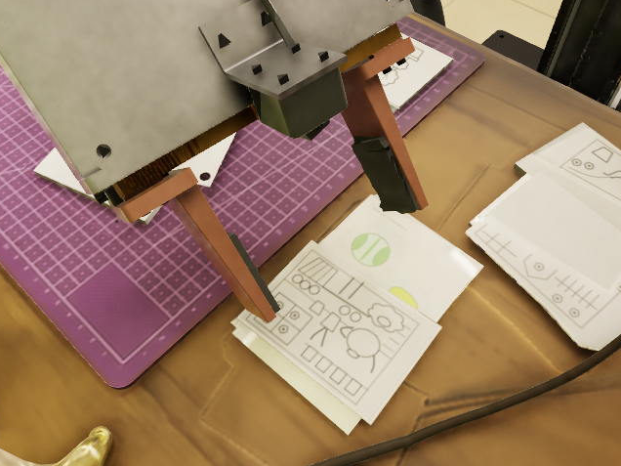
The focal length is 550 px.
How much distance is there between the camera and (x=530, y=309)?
26.6 cm

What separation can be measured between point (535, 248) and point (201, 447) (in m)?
0.18

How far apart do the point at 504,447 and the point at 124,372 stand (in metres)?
0.17

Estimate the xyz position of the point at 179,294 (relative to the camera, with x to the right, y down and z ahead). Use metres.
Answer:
(-0.065, 0.031, 0.273)

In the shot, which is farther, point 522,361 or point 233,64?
point 522,361

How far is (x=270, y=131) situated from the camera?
33.2 cm

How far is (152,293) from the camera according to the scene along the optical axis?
0.899 feet

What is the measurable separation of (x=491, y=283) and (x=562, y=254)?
38 mm

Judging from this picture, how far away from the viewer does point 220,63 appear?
0.19m

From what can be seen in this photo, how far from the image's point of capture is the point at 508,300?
0.881ft

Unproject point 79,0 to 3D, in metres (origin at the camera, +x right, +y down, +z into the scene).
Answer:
(-0.072, -0.072, 0.170)

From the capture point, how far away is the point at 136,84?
179 millimetres

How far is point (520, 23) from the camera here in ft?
6.03

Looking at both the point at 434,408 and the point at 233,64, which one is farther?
the point at 434,408

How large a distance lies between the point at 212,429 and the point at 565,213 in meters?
0.20

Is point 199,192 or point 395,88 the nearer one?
point 199,192

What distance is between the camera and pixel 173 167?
0.665 feet
